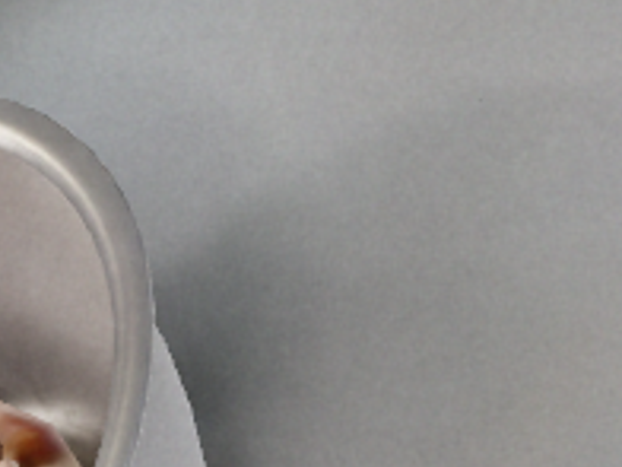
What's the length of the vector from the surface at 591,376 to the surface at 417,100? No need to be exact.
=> ~0.1 meters
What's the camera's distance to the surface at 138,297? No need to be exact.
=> ~1.2 meters
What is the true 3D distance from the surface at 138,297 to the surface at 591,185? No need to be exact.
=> ~0.1 meters
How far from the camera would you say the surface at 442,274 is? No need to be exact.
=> ~1.2 meters
